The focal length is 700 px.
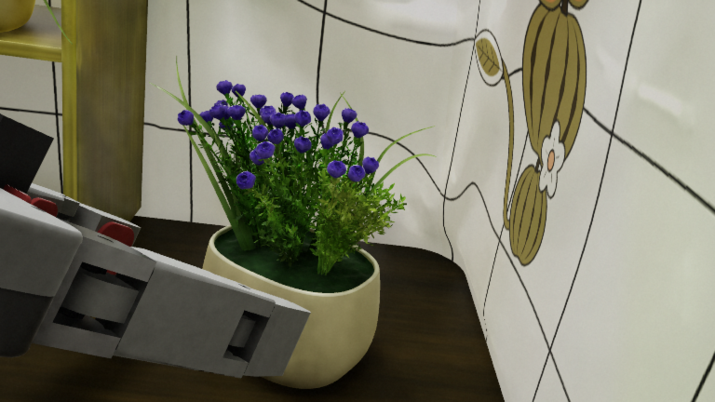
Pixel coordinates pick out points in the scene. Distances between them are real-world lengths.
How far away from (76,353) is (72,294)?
21.4cm

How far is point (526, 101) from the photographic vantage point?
42.8cm

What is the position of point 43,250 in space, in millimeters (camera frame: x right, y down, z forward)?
(-90, 14, 201)

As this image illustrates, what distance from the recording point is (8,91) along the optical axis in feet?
1.911

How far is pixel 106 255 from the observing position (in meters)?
0.235

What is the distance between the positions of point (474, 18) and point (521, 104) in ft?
0.290

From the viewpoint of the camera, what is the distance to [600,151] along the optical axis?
32.6 centimetres

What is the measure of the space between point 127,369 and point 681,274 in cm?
31.4

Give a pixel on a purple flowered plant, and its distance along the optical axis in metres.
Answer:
(288, 271), 0.422 metres

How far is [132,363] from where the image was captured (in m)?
0.424

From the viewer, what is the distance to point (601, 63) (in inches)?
12.82

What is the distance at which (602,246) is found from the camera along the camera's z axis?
1.034 feet

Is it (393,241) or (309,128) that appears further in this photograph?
(393,241)

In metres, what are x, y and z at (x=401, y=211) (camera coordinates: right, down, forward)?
(0.038, 0.009, 0.606)

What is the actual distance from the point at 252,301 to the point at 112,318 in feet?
0.219

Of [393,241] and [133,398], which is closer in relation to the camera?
[133,398]

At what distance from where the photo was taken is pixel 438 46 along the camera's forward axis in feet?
1.725
